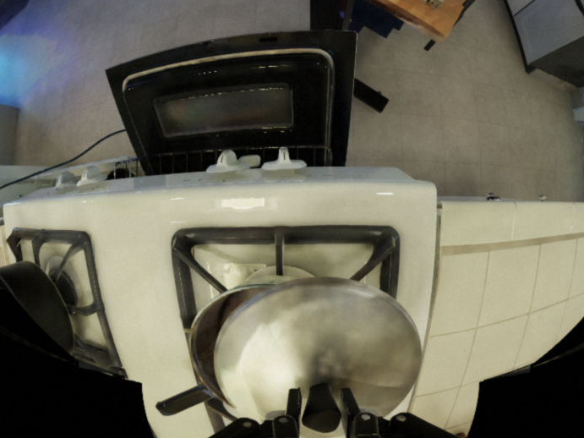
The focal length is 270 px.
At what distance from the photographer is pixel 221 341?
0.169 metres

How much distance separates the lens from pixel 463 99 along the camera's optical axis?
1080 mm

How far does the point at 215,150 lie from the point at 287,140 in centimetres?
21.6

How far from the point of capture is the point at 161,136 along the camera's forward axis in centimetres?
71.5

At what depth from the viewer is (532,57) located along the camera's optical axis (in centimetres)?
84.9

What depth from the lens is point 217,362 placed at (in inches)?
6.75

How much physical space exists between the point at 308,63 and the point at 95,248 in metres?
0.571

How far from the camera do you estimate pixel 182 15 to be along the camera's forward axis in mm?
1114

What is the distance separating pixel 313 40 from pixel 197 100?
342 mm

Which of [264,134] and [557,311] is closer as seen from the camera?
[557,311]

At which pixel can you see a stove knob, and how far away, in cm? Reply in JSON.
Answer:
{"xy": [93, 177], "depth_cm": 35.3}

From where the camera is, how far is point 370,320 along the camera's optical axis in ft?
0.519

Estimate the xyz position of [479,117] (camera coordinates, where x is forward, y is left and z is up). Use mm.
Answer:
(1083, -973, 531)

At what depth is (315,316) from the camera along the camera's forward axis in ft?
0.520

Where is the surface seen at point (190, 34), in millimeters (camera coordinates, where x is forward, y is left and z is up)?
(1126, 555, 986)

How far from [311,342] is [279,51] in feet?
2.067

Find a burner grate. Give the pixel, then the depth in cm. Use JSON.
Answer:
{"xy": [56, 237], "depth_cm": 30.1}

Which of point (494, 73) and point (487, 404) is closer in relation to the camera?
point (487, 404)
